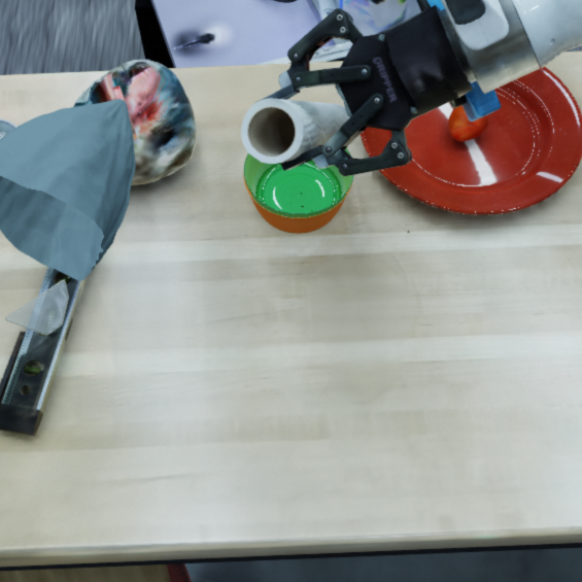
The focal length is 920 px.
less depth (pixel (484, 283) vs pixel (448, 98)):
Pixel (448, 98)
pixel (328, 425) depth estimate:
0.906 meters
spatial distance pixel (405, 333) to pixel (182, 164):
0.313 meters
pixel (487, 203) range from camera:
1.011 meters
